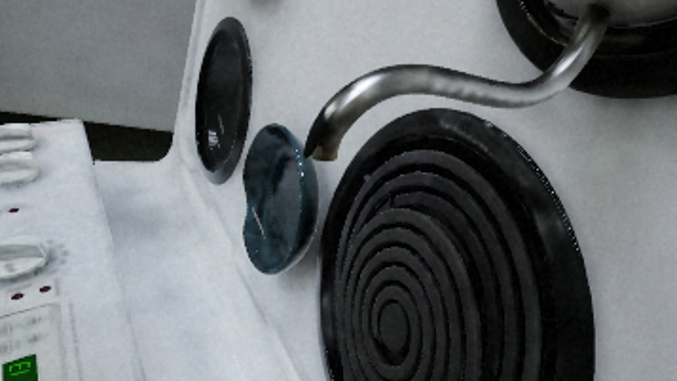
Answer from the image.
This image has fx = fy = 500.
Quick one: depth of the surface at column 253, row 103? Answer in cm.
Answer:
around 54.5 cm
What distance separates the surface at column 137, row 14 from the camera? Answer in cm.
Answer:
around 90.3 cm
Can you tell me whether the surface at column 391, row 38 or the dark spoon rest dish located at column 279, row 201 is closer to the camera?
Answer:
the surface at column 391, row 38
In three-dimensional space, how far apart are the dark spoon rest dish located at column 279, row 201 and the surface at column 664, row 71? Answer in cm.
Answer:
around 34.1 cm
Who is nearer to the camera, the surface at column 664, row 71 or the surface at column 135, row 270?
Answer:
the surface at column 664, row 71
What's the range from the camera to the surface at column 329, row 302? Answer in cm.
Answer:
around 39.1 cm
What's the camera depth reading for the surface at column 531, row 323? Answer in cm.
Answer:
around 21.0 cm
